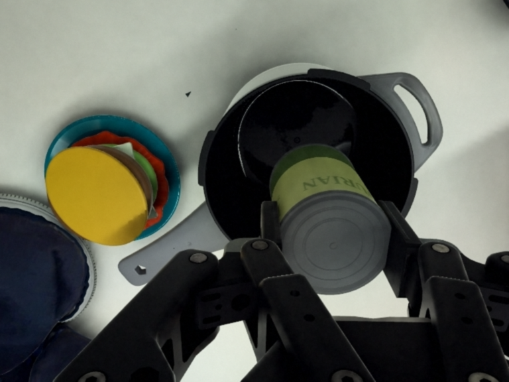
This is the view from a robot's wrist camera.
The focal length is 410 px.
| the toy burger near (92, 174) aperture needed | 73 mm. |
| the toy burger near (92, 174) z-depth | 263 mm. |
